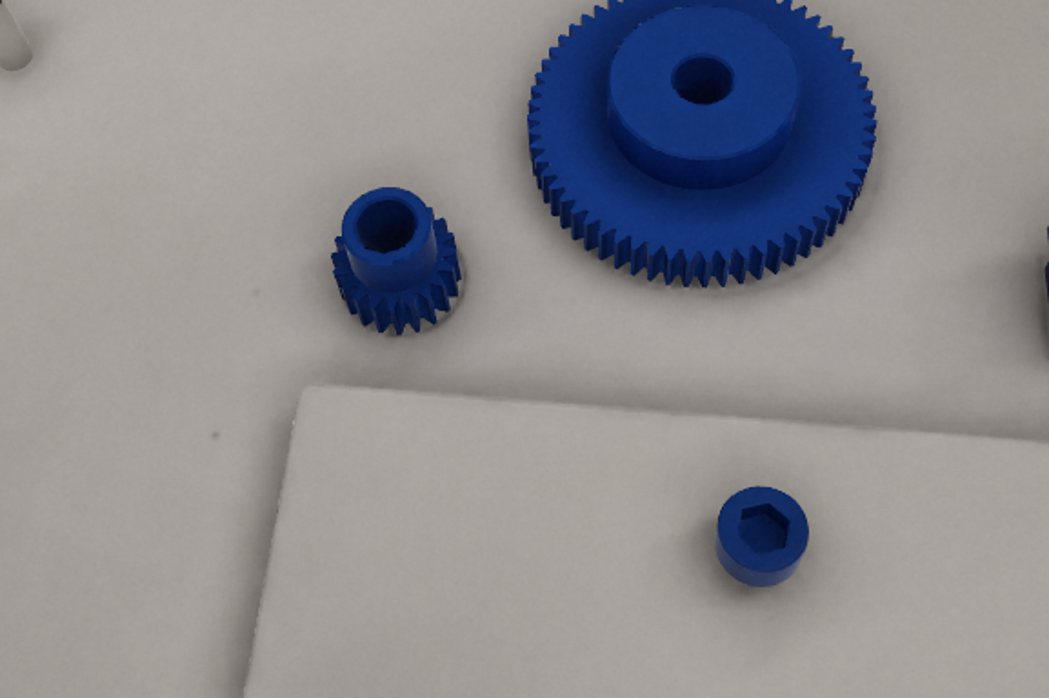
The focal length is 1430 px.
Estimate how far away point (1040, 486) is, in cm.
21.9
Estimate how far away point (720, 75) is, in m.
0.258
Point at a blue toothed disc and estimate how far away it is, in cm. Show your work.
Pixel: (731, 129)
Endpoints: (527, 131), (874, 131)
Apparent size = 874 − 527 = 347 px
Physical size ≈ 6.2 cm
Depth = focal length × physical size / apparent size = 1430 × 6.2 / 347 = 25.6 cm
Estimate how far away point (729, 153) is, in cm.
24.6
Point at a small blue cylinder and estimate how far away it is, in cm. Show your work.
Pixel: (751, 555)
Endpoints: (761, 487), (761, 587)
Apparent size = 587 − 487 = 100 px
Physical size ≈ 1.4 cm
Depth = focal length × physical size / apparent size = 1430 × 1.4 / 100 = 20.0 cm
